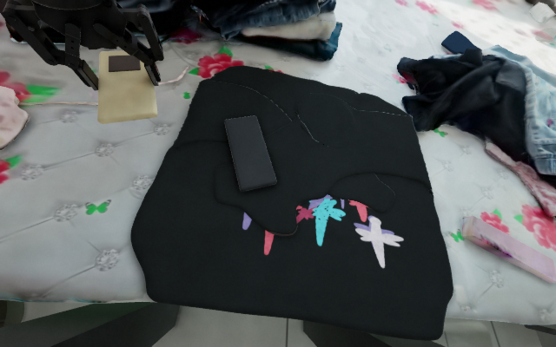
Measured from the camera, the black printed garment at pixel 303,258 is 12.5 in away.
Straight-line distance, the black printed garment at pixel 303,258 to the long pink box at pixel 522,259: 18.0 in.
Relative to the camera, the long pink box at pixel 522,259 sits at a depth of 14.9 in.
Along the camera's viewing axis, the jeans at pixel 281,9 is 19.5 in out.
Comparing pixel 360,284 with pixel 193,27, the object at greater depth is pixel 193,27.
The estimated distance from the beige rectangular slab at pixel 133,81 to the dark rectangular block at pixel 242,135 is 7.7 in.
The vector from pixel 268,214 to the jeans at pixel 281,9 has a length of 21.0 in.
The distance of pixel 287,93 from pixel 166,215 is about 15.1 in.
